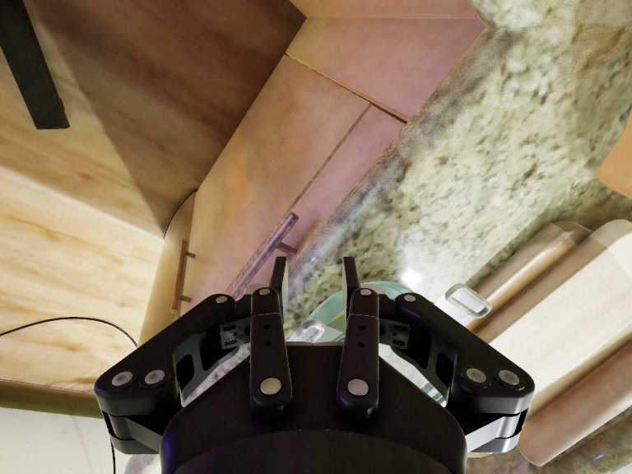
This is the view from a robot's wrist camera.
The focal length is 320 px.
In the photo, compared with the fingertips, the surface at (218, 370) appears lower.
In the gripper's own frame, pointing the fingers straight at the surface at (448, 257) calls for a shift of 11.6 cm right and 3.2 cm down.
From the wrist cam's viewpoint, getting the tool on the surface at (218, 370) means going down.
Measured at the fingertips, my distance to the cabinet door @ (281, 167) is 32.6 cm.
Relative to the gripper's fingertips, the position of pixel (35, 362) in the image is lower.
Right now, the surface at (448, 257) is 14.7 cm from the gripper tips.
